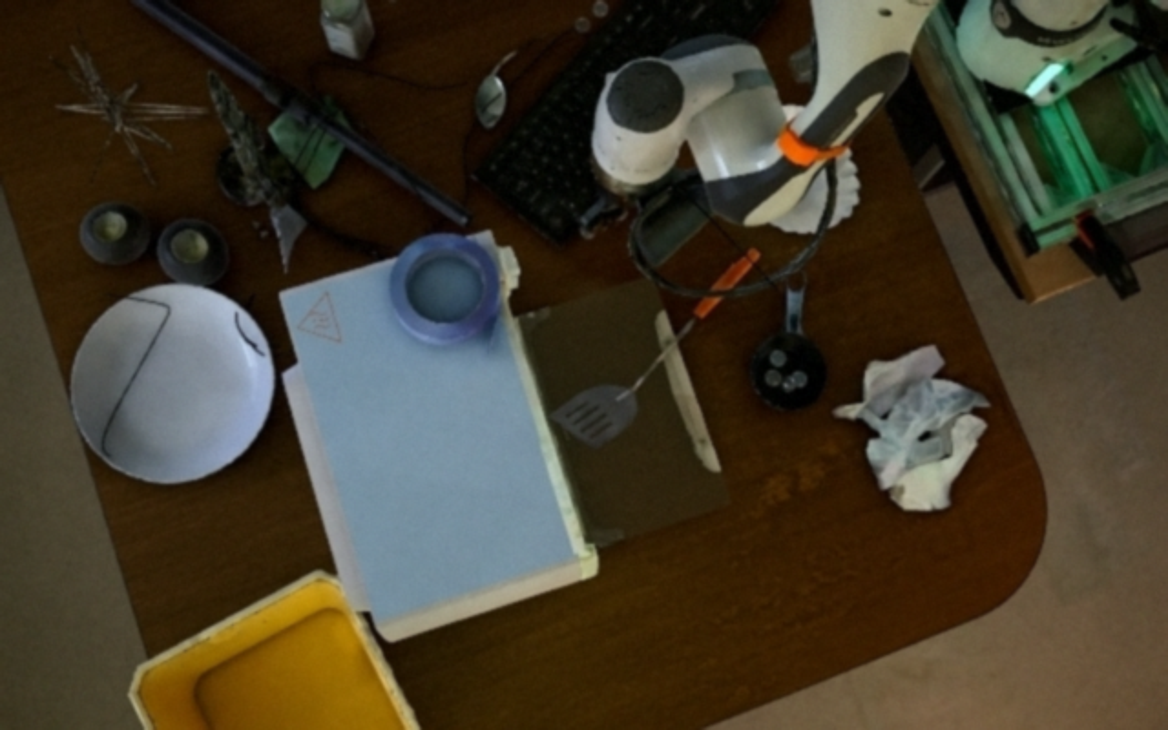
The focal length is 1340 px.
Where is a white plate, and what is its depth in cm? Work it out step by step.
Position in the image: (165, 396)
Endpoints: (71, 384), (273, 384)
Span in pixels = 273 - 71 = 202 px
Physical span ≈ 22.1 cm
Depth = focal length · physical span / span in pixels = 1340 · 22.1 / 202 = 146.6 cm
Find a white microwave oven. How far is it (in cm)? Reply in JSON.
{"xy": [437, 504], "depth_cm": 129.8}
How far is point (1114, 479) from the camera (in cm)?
230.5
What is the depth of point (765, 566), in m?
1.50
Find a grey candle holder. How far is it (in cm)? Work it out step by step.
Position in the image: (181, 250)
Endpoints: (156, 252), (228, 252)
Span in pixels = 228 - 156 = 72 px
Physical span ≈ 7.7 cm
Depth = focal length · physical span / span in pixels = 1340 · 7.7 / 72 = 143.3 cm
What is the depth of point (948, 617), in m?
1.50
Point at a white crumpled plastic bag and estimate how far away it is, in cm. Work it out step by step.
Position in the image: (909, 413)
Endpoints: (865, 375), (959, 469)
Span in pixels = √((959 - 865)² + (469 - 375)²) = 133 px
Physical span ≈ 15.3 cm
Depth = focal length · physical span / span in pixels = 1340 · 15.3 / 133 = 154.2 cm
